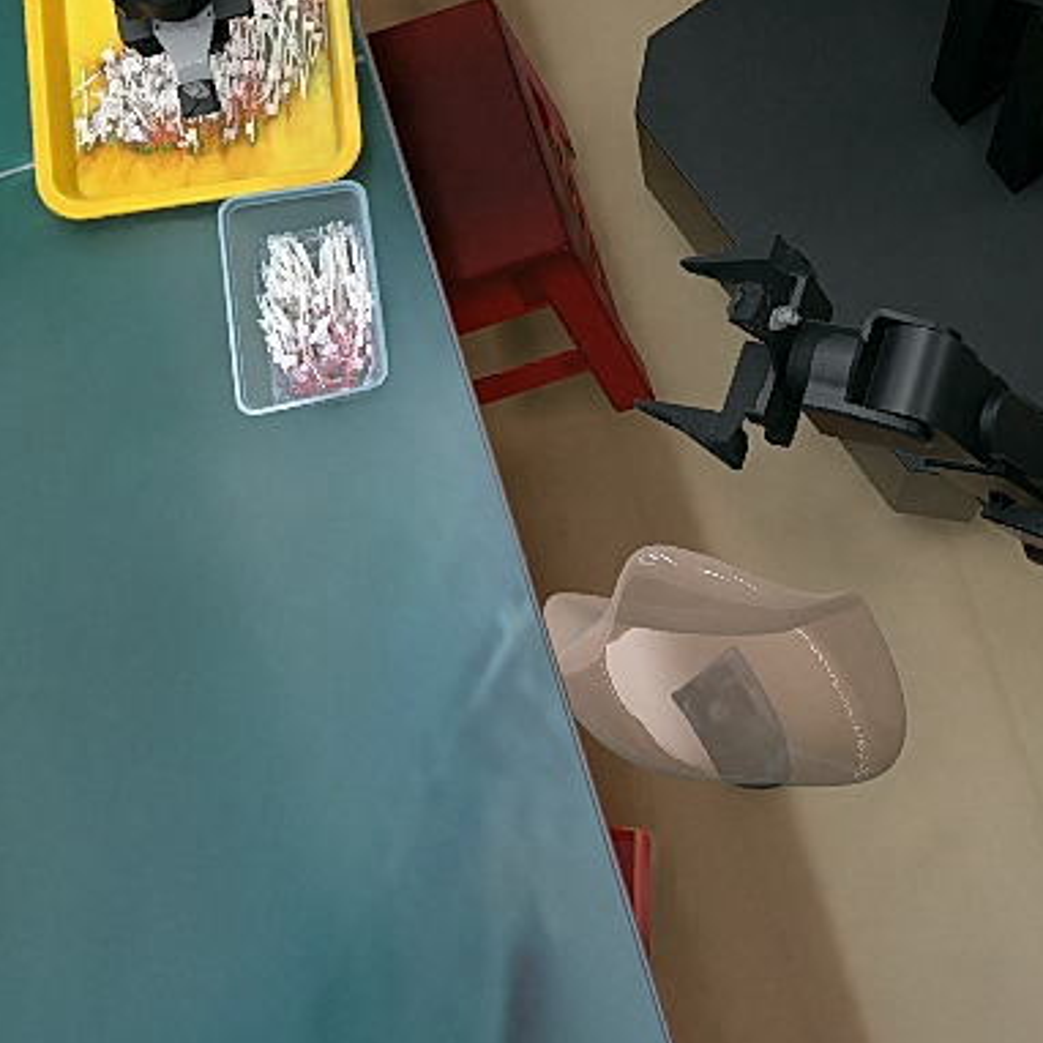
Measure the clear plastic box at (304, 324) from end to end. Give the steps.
True size ~ 17.6 cm
Endpoints: (287, 188), (315, 406)
Size in pixels = sqrt((315 - 287)**2 + (406 - 188)**2) = 220 px
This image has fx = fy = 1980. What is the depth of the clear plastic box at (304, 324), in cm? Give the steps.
Distance from the camera = focal length * true size / size in pixels = 1980 * 17.6 / 220 = 158.4 cm
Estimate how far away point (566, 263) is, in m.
1.89
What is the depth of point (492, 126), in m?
1.89
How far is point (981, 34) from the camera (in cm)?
185.9
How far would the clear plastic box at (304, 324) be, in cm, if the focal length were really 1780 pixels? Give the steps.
Distance from the camera = focal length * true size / size in pixels = 1780 * 17.6 / 220 = 142.4 cm
